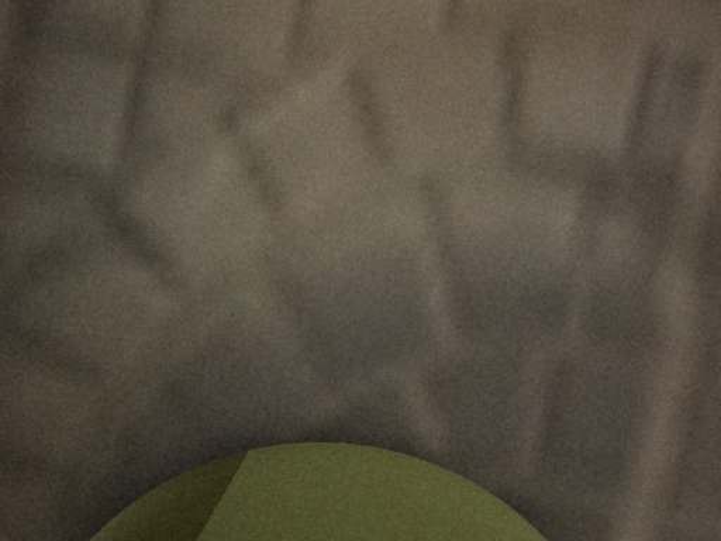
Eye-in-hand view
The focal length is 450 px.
I need to know: is point x=421, y=524 over 200 millimetres from the camera? Answer yes or no.
No.

Quick one: depth of point x=409, y=481? Give it in millimeters. Number only.
107

From where the camera is, is point x=286, y=502 the more distant one compared to point x=264, y=454? Answer yes or no.
No.

Depth estimate for point x=193, y=475, please. Give it in millimeters. Number only.
117

At what distance from the camera does point x=273, y=462 appear? Give it in millimeters. Number only.
112

Can you tell how far point x=361, y=462 is from the camera? Give it in millimeters. Number only.
112

If you stretched a string from point x=421, y=524 straight to point x=409, y=481, how long would it be? Give it in millimeters. Number only.
18

